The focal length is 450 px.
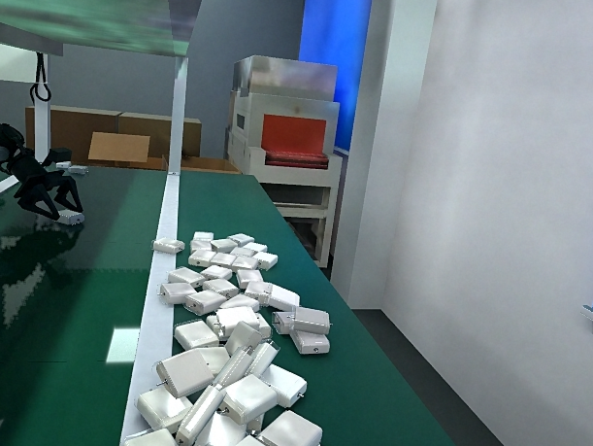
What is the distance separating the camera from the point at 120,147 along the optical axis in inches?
100.61

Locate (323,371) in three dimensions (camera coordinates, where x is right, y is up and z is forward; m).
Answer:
(0.033, -0.181, 0.558)

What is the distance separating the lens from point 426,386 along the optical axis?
184.2 cm

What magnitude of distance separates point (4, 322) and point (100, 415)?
0.235 metres

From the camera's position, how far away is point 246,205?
1.308 metres

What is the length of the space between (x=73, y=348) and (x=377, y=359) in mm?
381

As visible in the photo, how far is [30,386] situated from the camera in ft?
1.514

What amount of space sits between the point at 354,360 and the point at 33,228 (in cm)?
71.2

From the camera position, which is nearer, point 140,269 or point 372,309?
point 140,269

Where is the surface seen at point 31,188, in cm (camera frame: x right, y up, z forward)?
(-57.5, 7.6, 94.9)

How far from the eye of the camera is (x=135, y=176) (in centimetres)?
151.3

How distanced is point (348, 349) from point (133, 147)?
7.530 feet

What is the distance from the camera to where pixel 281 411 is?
47.9 cm

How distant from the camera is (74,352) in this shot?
527 mm

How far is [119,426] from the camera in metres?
0.427

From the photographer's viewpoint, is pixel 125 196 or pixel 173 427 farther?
pixel 125 196

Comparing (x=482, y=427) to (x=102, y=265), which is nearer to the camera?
(x=102, y=265)
